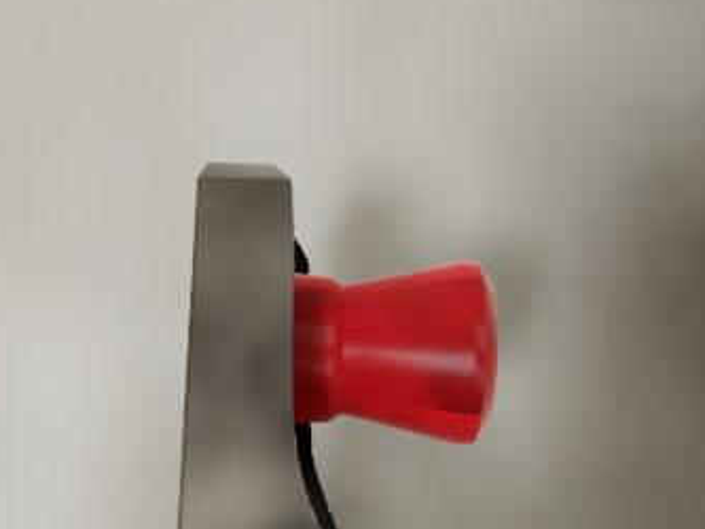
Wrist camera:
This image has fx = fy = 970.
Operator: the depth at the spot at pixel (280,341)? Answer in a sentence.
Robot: I'd estimate 11.9 cm.
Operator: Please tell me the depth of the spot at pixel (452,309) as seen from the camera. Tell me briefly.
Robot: Approximately 13.4 cm.
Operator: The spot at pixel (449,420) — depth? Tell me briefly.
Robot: Around 13.5 cm.
